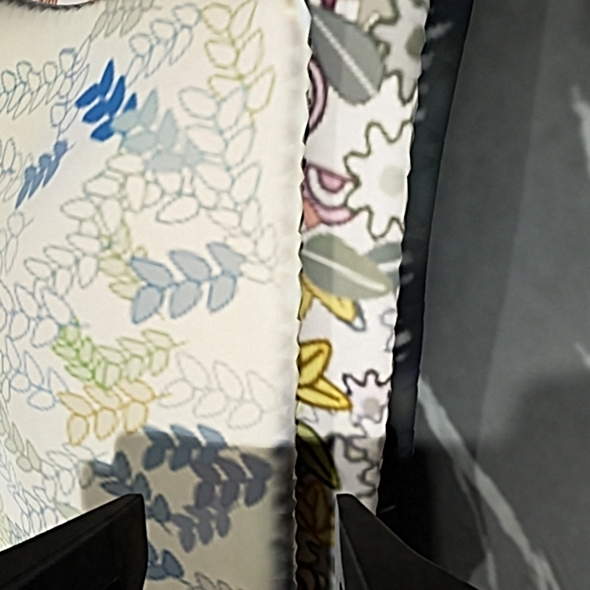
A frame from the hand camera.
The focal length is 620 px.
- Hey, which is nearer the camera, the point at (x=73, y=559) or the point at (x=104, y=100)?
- the point at (x=73, y=559)
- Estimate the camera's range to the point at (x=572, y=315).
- 171 millimetres
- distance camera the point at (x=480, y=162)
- 182 millimetres
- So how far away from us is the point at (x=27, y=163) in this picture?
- 186 millimetres
